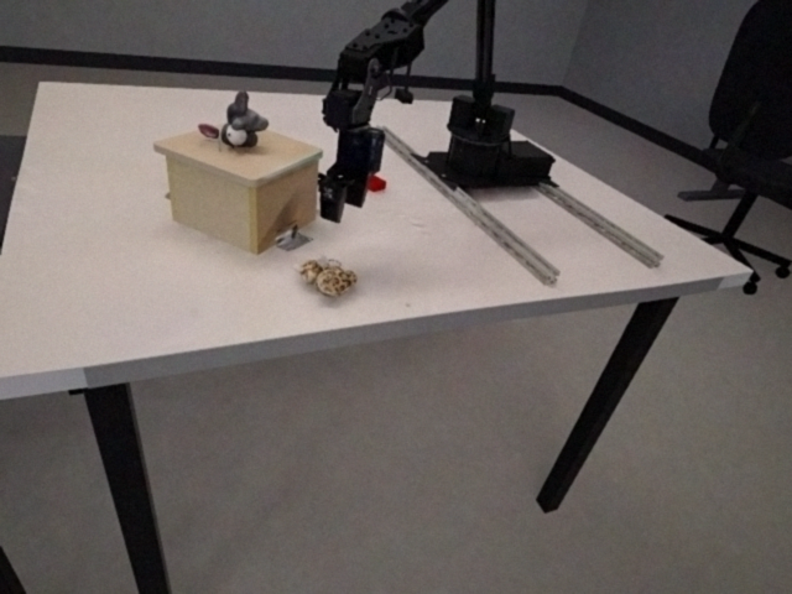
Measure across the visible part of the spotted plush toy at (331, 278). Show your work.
True size ≈ 5.7 cm
Edges: (306, 261), (346, 289)
Apparent size = √((346 - 306)² + (289 - 261)²) = 49 px
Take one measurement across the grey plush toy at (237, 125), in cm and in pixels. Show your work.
True size ≈ 6.0 cm
Edges: (217, 142), (255, 111)
Apparent size = √((255 - 217)² + (142 - 111)²) = 49 px
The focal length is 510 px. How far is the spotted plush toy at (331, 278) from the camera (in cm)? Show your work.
Distance = focal length × true size / apparent size = 510 × 5.7 / 49 = 59.3 cm
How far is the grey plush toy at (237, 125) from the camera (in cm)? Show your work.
Distance = focal length × true size / apparent size = 510 × 6.0 / 49 = 62.4 cm
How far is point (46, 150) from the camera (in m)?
0.794
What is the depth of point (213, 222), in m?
0.648
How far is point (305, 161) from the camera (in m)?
0.652
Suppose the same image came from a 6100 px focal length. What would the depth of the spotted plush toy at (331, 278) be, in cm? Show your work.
Distance = focal length × true size / apparent size = 6100 × 5.7 / 49 = 709.6 cm
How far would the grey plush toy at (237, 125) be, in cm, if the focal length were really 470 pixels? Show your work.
Distance = focal length × true size / apparent size = 470 × 6.0 / 49 = 57.6 cm
